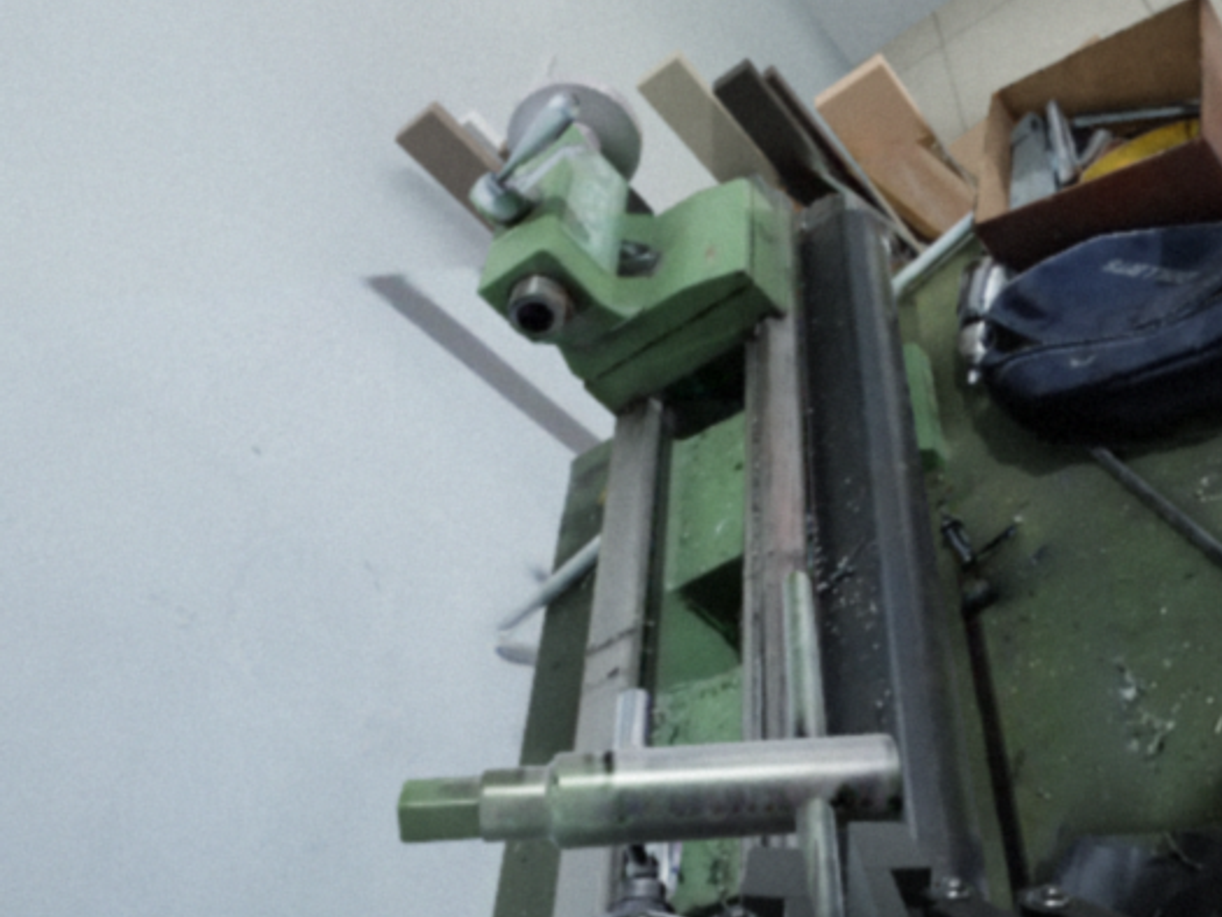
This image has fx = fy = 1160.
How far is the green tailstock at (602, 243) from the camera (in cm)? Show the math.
Real size ≈ 16.4 cm
Opposite edges: (486, 174), (754, 335)
Apparent size = √((754 − 486)² + (335 − 174)²) = 313 px
Distance = focal length × real size / apparent size = 1160 × 16.4 / 313 = 60.8 cm
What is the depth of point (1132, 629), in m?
0.583
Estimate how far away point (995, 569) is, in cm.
66.4
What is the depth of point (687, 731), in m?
0.536
